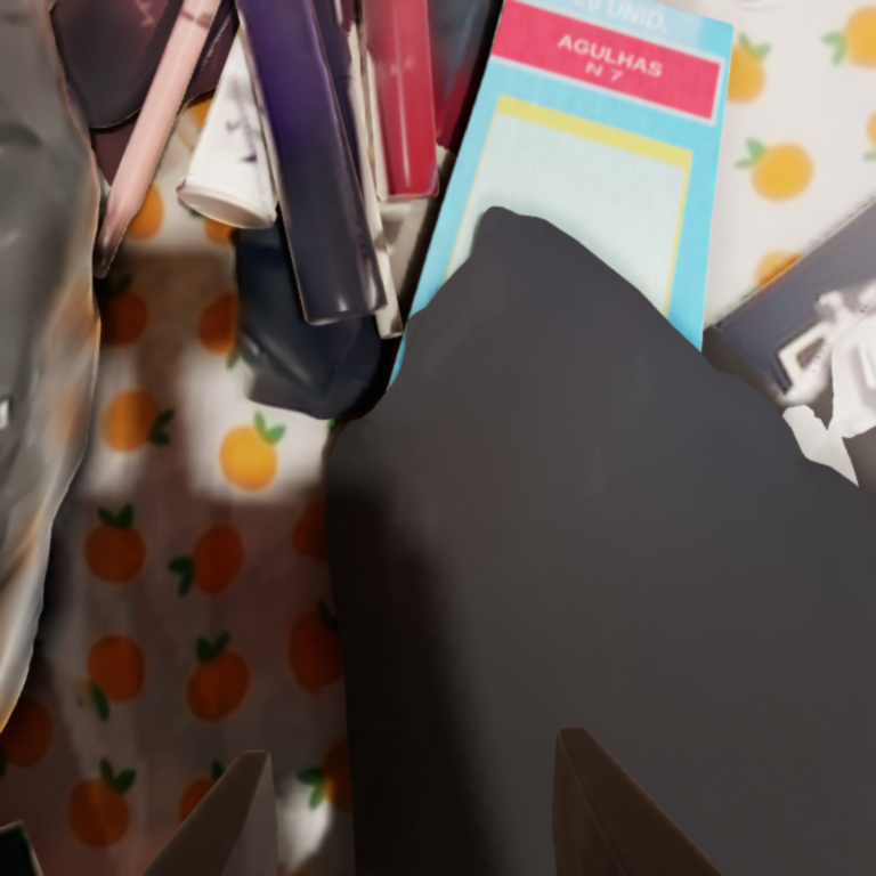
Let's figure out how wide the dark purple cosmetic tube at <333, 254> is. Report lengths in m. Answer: 0.022 m
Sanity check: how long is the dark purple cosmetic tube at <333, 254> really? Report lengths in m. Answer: 0.060 m
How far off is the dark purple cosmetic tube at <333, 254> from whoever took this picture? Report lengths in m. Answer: 0.261 m
